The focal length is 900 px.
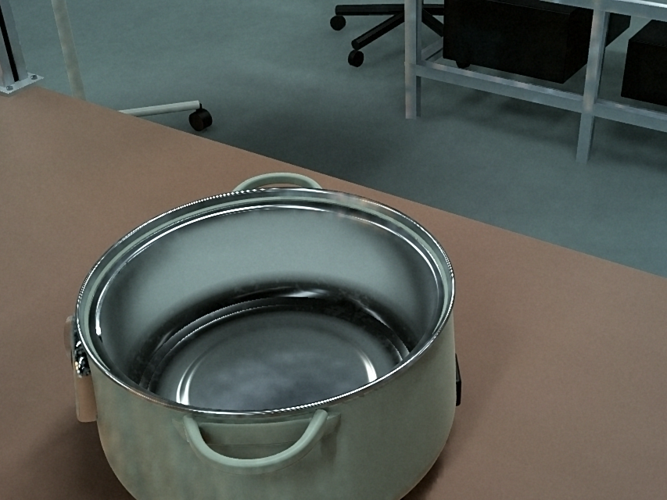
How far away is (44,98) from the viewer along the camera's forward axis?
117.1 cm

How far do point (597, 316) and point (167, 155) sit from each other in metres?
0.518

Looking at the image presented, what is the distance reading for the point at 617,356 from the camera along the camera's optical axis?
0.707m

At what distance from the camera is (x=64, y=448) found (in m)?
0.653

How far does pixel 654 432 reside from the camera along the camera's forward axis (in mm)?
639

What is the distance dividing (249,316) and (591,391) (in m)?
0.267

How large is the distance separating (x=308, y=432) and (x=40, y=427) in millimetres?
281

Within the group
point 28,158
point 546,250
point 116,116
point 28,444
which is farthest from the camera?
point 116,116

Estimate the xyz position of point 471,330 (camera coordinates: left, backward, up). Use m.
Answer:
(-0.114, -0.743, -0.066)

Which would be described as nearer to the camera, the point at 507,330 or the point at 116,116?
the point at 507,330

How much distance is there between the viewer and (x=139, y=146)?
3.432ft

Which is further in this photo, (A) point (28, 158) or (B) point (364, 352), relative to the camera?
(A) point (28, 158)

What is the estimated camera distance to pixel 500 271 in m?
0.809

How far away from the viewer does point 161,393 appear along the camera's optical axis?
0.642 metres

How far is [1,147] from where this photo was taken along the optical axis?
1061 millimetres

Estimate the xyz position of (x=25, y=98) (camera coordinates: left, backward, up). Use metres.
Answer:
(0.401, -1.176, 0.198)

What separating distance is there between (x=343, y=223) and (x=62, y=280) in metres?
0.301
